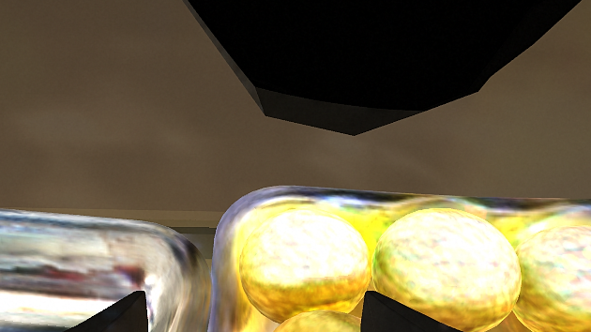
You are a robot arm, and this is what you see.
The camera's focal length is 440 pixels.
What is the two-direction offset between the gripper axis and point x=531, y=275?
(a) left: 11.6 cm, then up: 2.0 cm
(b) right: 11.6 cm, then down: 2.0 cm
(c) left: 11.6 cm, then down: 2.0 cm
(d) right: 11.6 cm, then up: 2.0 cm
(b)
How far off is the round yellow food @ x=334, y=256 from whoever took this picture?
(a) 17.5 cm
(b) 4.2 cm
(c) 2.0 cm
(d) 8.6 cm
(a)
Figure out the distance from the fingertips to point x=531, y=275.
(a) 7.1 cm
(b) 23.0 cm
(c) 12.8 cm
(c)
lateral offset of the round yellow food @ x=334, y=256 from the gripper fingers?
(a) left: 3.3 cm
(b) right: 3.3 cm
(b)
